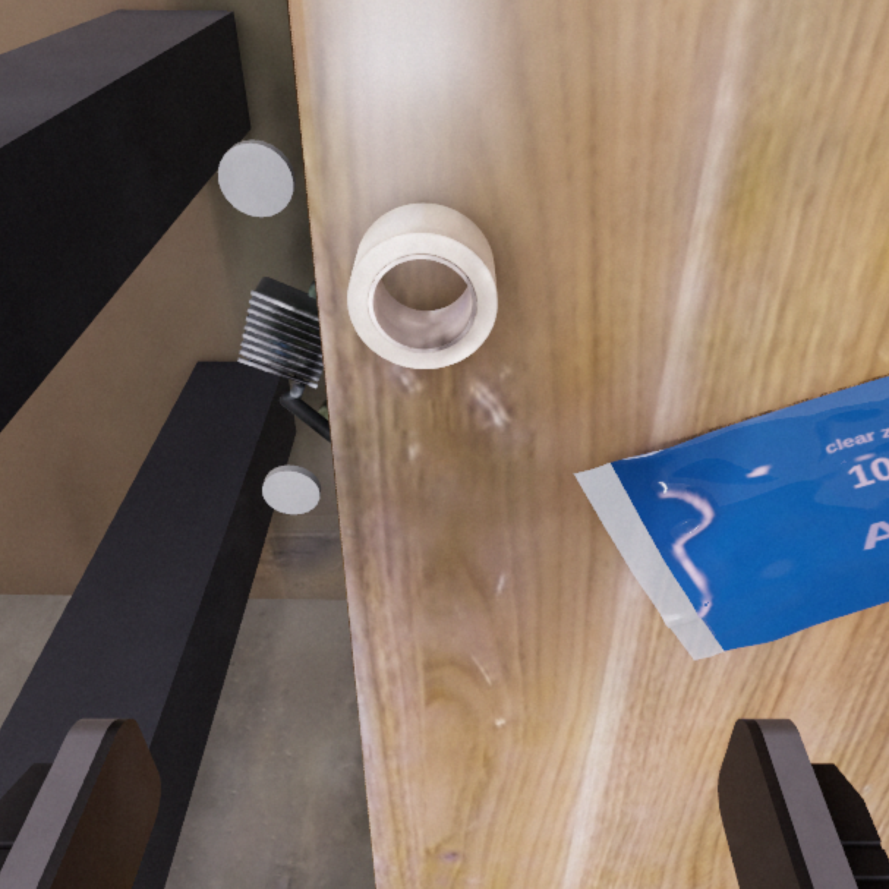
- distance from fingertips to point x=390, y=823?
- 327 millimetres
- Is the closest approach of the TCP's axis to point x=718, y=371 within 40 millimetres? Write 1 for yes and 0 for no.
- 0
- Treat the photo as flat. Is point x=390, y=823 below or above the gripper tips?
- below
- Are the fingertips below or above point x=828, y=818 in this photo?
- above
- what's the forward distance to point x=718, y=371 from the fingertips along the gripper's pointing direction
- 139 millimetres
